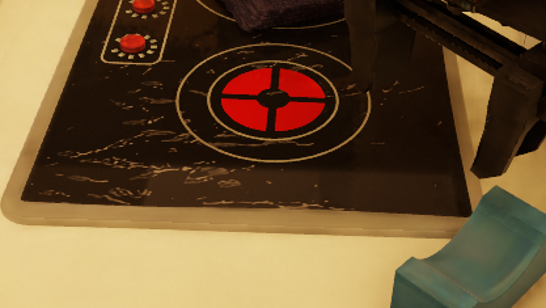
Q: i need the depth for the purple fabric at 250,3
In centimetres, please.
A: 46.1
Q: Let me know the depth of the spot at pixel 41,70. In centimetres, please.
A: 44.1
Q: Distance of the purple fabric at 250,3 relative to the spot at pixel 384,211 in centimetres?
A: 15.1
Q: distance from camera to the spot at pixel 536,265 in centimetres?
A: 32.8
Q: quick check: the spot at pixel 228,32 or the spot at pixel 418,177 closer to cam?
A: spot at pixel 418,177
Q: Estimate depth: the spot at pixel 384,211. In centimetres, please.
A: 36.3
